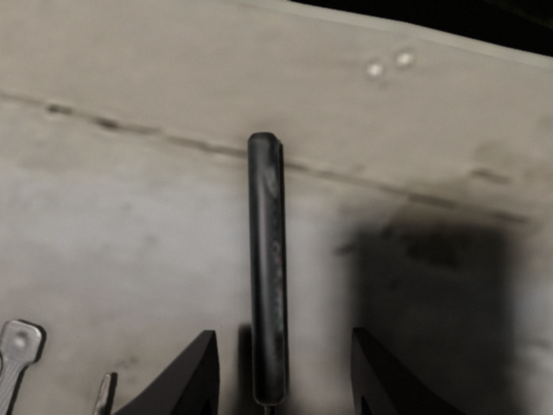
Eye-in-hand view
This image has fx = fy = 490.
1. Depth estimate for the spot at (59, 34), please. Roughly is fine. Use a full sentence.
The spot at (59, 34) is at a depth of 14 cm.
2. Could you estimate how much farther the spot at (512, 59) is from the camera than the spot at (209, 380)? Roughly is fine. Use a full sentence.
Relative to the spot at (209, 380), the spot at (512, 59) is further back by 4 cm.
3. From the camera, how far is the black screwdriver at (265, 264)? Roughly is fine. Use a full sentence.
Looking through the camera, the black screwdriver at (265, 264) is about 13 cm away.
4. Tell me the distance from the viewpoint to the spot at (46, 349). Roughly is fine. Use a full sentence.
The camera sees the spot at (46, 349) at a depth of 14 cm.
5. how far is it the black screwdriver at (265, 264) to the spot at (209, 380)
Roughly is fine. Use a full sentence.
The Euclidean distance from the black screwdriver at (265, 264) to the spot at (209, 380) measures 4 cm.
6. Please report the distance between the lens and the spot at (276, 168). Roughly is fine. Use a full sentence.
Measured from the camera, the spot at (276, 168) is 13 cm away.
